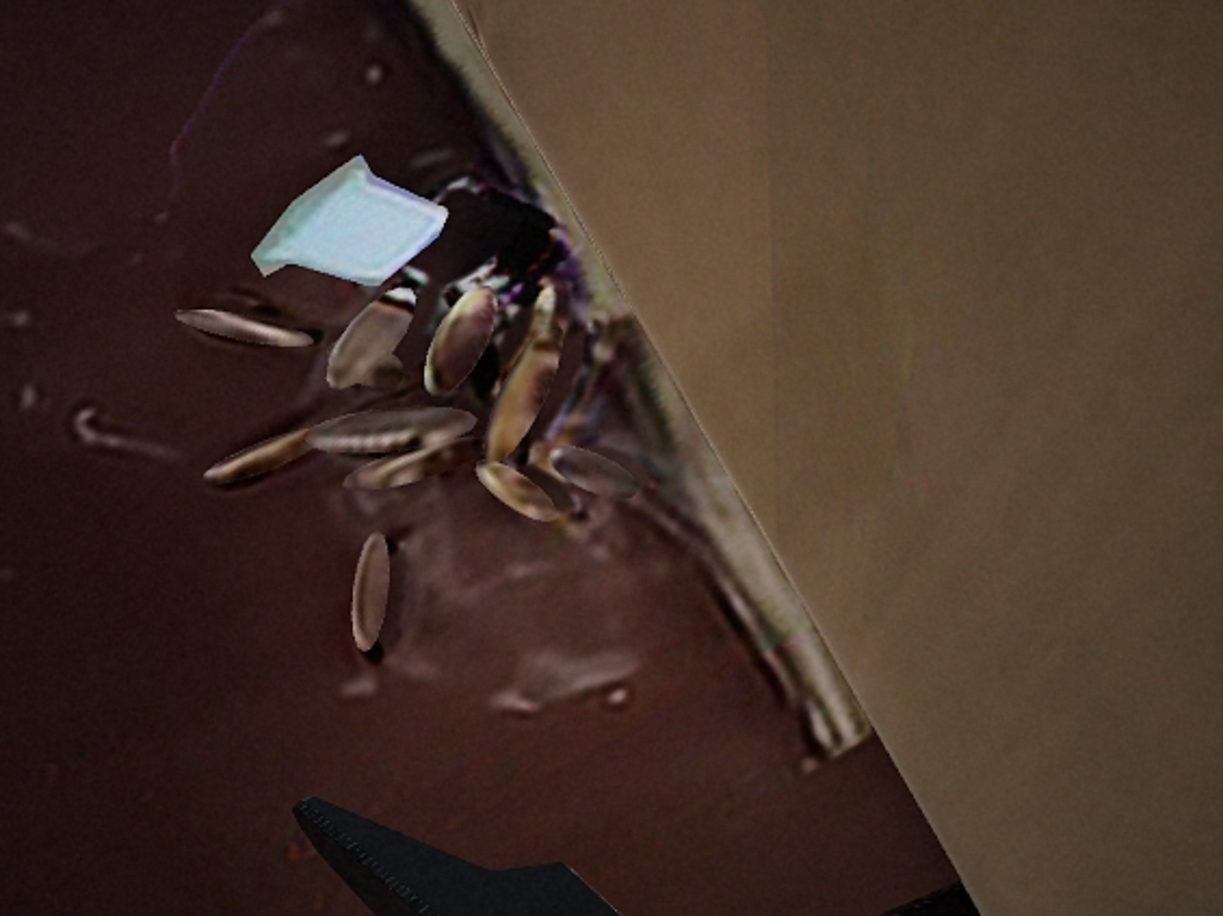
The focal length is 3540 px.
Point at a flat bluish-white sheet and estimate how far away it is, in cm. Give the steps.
Location: (375, 221)
Endpoints: (310, 188), (385, 278)
Apparent size = √((385 − 310)² + (278 − 188)²) = 117 px
Real size ≈ 2.2 cm
Distance = focal length × real size ÷ apparent size = 3540 × 2.2 ÷ 117 = 66.6 cm
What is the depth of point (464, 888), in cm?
33.9
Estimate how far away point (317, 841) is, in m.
0.361
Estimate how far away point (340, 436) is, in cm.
60.2
